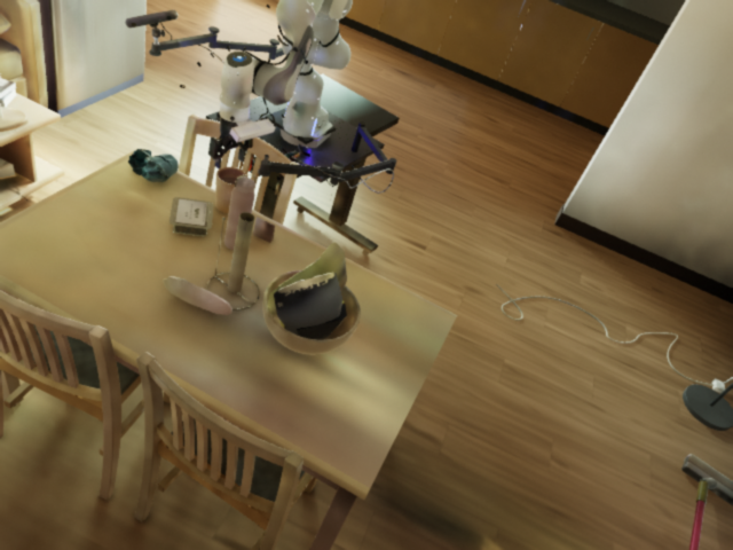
Is the teal cloth located at (155, 169) nearer the camera than the dining chair located at (255, 471), or is it the reverse?
[1] the dining chair
[2] the teal cloth
[1] the dining chair
camera distance: the spot at (314, 528) less than the cylinder located at (243, 224)?
[1] Yes
[2] No
[2] No
What distance separates the cylinder located at (243, 224) from the dining chair located at (255, 471)?
[1] 0.18 m
[2] 0.35 m
[3] 0.72 m
[3] 0.72 m
Work out which of the spot at (568, 480) and the wooden chair located at (26, 353) is closer to the camera.
[1] the wooden chair located at (26, 353)
[2] the spot at (568, 480)
[1] the wooden chair located at (26, 353)
I want to know how far the spot at (523, 507) is from the camera.
[1] 1.39 m
[2] 2.44 m
[3] 0.79 m
[2] 2.44 m
Answer this for the image: the spot at (454, 289) closer to the camera than the spot at (141, 300)?
[1] Yes
[2] No
[2] No
What depth does the camera see the spot at (289, 71) at?
[1] 7.05 m
[2] 1.76 m
[3] 3.52 m
[2] 1.76 m
How far off is the spot at (180, 275) from whoever took this picture?
[1] 2.61 m
[2] 1.84 m
[2] 1.84 m
